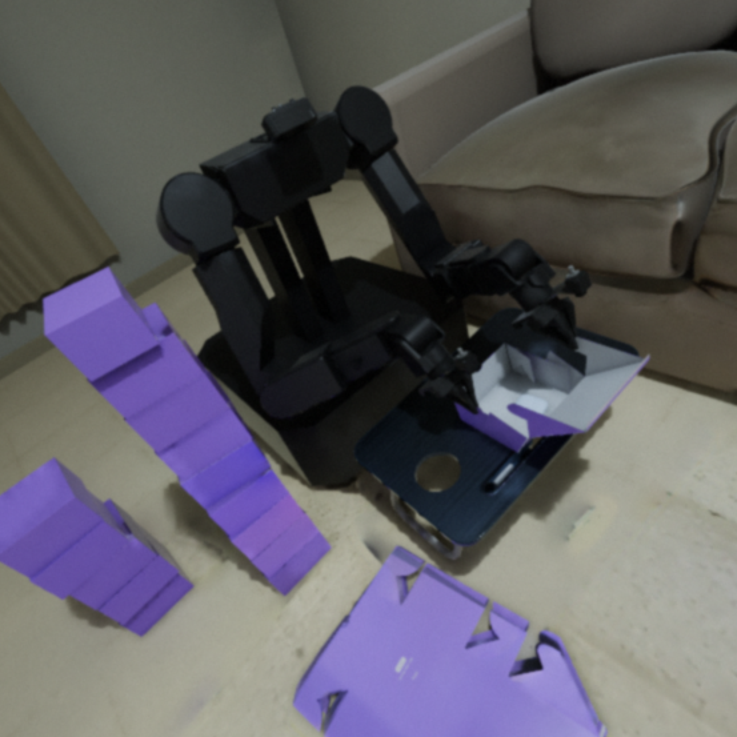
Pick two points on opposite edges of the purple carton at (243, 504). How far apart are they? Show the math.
Physical size ~ 12.7 cm
Endpoints: (217, 524), (278, 479)
Size in pixels = sqrt((278 - 217)**2 + (524 - 479)**2) = 76 px
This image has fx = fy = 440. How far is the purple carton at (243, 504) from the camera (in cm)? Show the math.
Depth = focal length * physical size / size in pixels = 440 * 12.7 / 76 = 73.5 cm
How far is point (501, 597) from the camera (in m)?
0.82
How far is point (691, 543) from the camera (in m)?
0.81
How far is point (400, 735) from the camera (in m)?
0.69
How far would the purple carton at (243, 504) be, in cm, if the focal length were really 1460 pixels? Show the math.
Depth = focal length * physical size / size in pixels = 1460 * 12.7 / 76 = 244.0 cm
